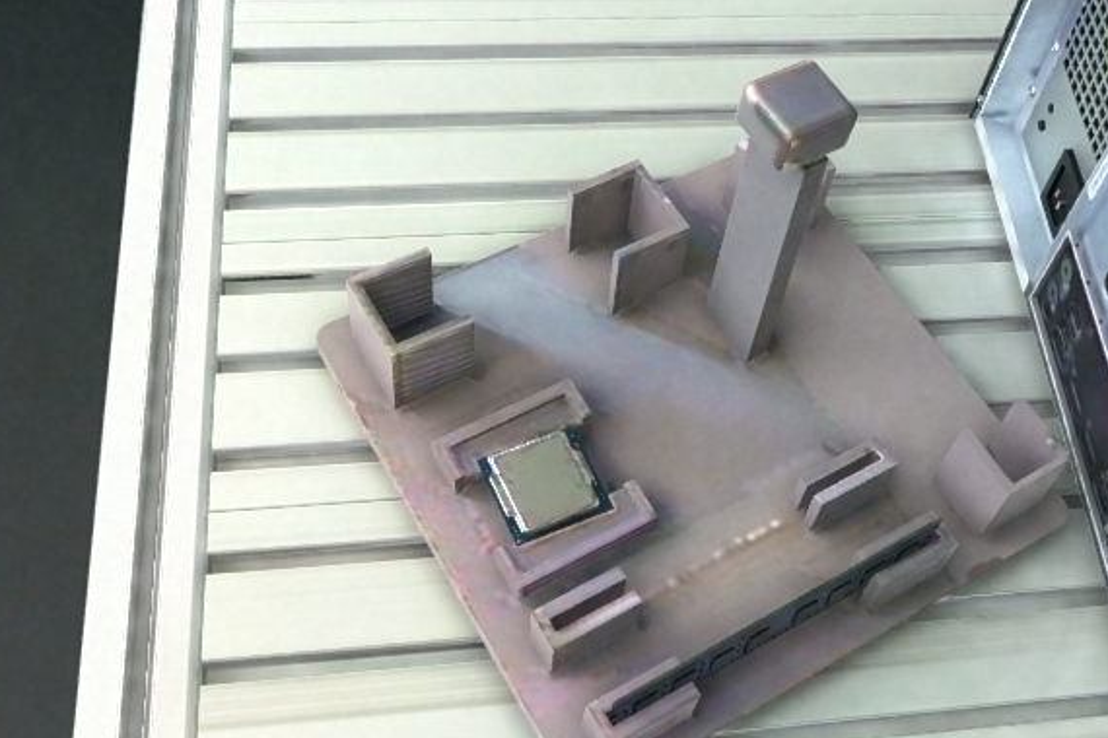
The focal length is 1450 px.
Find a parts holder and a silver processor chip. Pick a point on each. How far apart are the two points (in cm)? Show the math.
Parts holder: at (702, 437), depth: about 55.2 cm
Silver processor chip: at (547, 494), depth: about 51.6 cm
Offset across the image: about 5.8 cm
Depth offset = 55.2 - 51.6 = 3.6 cm
Distance = sqrt(offset across the image^2 + depth offset^2) = sqrt(5.8^2 + 3.6^2) = 6.8 cm
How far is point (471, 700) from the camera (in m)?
0.494
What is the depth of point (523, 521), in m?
0.509
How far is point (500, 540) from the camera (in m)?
0.519
